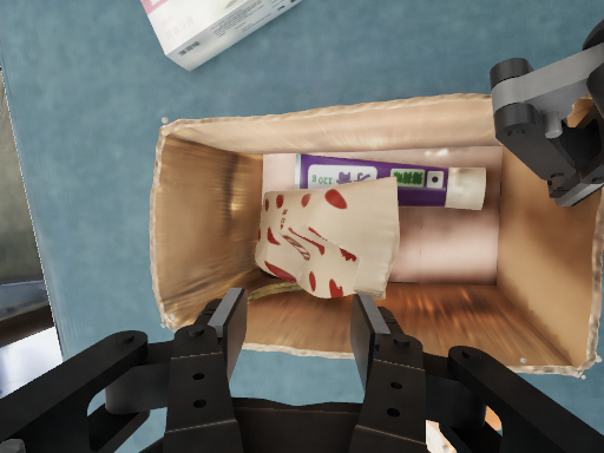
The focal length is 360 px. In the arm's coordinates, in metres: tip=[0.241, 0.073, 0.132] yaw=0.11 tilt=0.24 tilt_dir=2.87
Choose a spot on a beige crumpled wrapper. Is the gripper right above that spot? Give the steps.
Beige crumpled wrapper: pixel (329, 263)
Where the gripper would land: (333, 268)
Gap right in the picture ~ -0.004 m
Gap up in the picture ~ 0.001 m
Picture right, in the arm's axes = (cos(yaw), sin(yaw)) = (cos(0.11), sin(0.11)) = (0.994, 0.110)
Picture up, in the arm's axes = (-sin(yaw), cos(yaw)) = (-0.110, 0.994)
Move = gap right * picture right + gap up * picture up = -0.004 * (0.994, 0.110) + 0.001 * (-0.110, 0.994) = (-0.004, 0.001) m
New position = tip + move = (0.241, 0.073) + (-0.004, 0.001) = (0.237, 0.074) m
Length of the move = sqrt((-0.004)**2 + 0.001**2) = 0.004 m
Lined up (within 0.02 m)? 0.004 < 0.02, so yes
